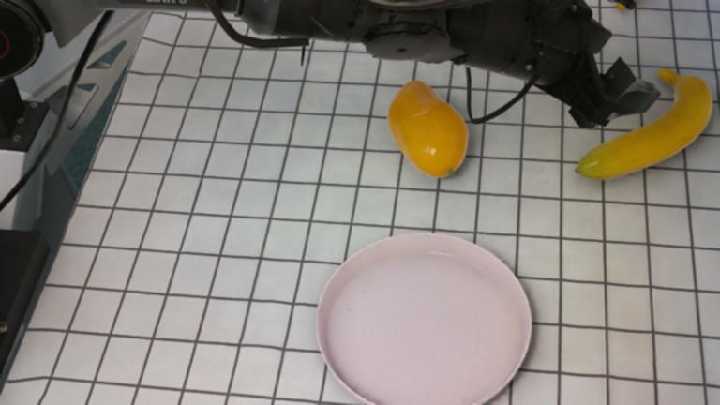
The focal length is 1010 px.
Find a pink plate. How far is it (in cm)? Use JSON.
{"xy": [395, 289], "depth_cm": 91.2}
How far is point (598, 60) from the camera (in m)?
1.09
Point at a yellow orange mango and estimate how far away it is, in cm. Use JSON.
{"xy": [413, 124], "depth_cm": 97.0}
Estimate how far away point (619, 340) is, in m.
0.87
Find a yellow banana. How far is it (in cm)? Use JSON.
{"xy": [614, 151], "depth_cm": 95.7}
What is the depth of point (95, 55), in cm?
123.2
